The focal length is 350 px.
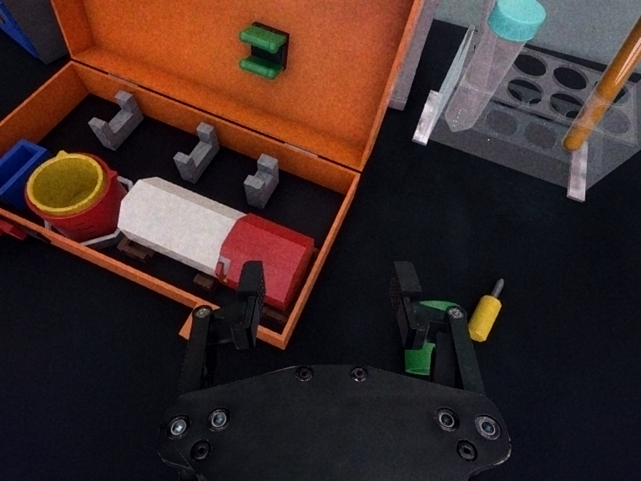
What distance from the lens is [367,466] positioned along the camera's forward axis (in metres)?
0.084

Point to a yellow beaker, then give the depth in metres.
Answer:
(45, 188), 0.256 metres

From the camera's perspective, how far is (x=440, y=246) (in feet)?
0.996

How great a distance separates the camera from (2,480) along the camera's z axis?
211mm

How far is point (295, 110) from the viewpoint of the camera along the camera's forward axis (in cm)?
29.8

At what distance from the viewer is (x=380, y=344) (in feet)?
0.865

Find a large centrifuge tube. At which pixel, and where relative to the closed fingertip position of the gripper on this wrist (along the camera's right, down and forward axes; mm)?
[494, 58], offset (126, -153, 110)

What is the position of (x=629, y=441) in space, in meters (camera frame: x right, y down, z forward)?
(0.218, 0.141, 0.249)

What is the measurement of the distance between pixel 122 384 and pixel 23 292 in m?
0.105

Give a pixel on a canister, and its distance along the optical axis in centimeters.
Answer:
(160, 215), 23.4 centimeters

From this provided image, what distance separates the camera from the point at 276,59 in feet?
0.876

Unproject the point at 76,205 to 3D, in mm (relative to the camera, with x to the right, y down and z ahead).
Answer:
(-165, -23, 238)

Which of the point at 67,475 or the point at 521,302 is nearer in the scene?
the point at 67,475

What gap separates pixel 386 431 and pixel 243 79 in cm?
28.7

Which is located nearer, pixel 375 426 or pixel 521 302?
pixel 375 426

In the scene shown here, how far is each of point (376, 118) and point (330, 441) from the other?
21.3cm

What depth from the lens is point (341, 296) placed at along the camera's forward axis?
10.91 inches

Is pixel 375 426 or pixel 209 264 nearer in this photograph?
pixel 375 426

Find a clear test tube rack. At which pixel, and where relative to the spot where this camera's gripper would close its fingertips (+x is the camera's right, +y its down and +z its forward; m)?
[502,125], offset (0.179, -0.132, 0.201)

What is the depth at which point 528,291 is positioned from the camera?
0.292 meters

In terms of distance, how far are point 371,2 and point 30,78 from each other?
0.342m
